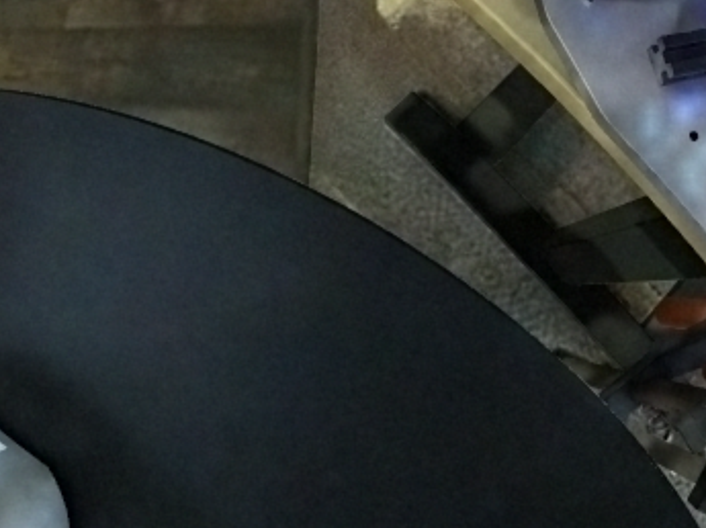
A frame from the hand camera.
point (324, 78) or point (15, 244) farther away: Point (324, 78).
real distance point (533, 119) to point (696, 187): 69.3 centimetres.
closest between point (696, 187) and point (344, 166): Point (696, 187).
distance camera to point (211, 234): 29.6 centimetres.
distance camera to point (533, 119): 96.2 centimetres.
